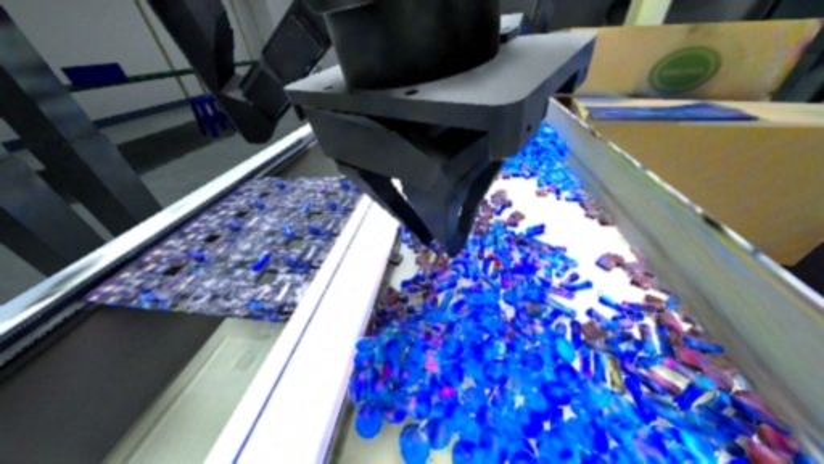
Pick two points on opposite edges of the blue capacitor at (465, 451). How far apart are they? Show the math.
Real size: about 1.5 cm
Edge pixels: (440, 451), (479, 451)
Size in the image = 479 - 440 = 39 px
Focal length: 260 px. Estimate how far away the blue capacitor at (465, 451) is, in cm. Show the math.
Depth = focal length * real size / size in the image = 260 * 1.5 / 39 = 10.0 cm
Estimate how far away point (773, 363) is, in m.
0.105
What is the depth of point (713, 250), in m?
0.131
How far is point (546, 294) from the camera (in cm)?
16.4
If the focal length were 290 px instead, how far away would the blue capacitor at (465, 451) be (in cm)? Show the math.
Depth = focal length * real size / size in the image = 290 * 1.5 / 39 = 11.2 cm
